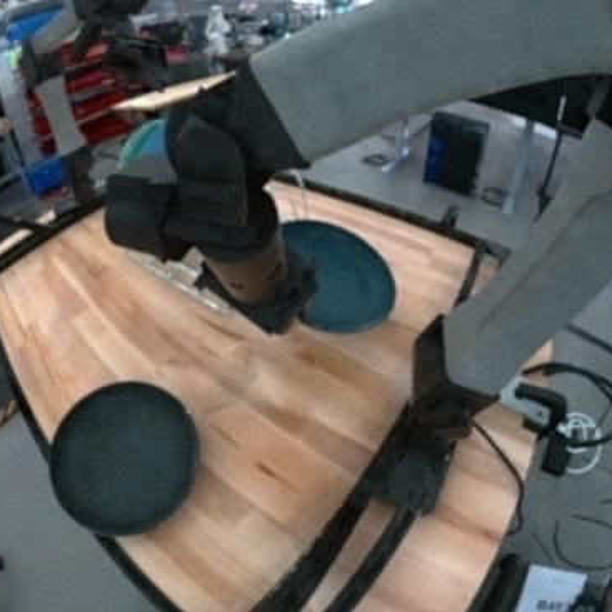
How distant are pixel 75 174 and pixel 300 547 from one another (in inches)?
33.93

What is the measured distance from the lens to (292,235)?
0.47m

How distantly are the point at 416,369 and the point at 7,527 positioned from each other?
1562mm

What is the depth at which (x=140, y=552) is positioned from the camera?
0.835 ft

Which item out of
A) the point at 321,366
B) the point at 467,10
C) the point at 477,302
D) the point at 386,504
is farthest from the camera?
the point at 321,366

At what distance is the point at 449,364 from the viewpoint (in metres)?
0.23

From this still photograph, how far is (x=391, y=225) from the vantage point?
0.66 metres

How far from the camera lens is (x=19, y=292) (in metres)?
0.52

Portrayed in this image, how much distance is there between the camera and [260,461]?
342 mm

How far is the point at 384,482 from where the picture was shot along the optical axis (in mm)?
307

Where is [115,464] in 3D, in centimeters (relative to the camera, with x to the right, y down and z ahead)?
(-21.6, 19.1, 31.7)

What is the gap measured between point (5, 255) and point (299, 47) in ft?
2.98

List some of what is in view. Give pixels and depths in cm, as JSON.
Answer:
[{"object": "black plate", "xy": [147, 467], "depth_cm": 32.0}]

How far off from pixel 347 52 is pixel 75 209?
2.831 feet

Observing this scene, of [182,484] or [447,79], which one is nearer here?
[447,79]

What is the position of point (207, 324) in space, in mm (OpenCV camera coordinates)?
(-145, 28, 479)

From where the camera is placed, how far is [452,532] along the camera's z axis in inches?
10.90

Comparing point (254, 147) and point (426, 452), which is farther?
point (426, 452)
